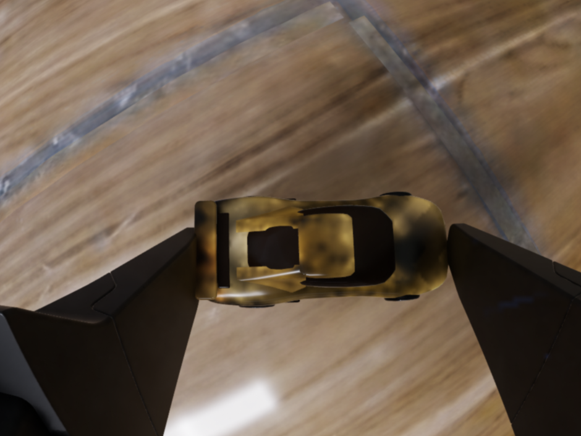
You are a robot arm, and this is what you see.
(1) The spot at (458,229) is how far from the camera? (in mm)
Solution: Looks like 102 millimeters.
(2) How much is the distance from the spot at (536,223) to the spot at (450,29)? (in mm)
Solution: I'd say 143 millimeters.
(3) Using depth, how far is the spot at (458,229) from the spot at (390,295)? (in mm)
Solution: Just about 26 millimeters.
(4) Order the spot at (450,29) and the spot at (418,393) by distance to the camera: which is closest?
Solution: It's the spot at (418,393).
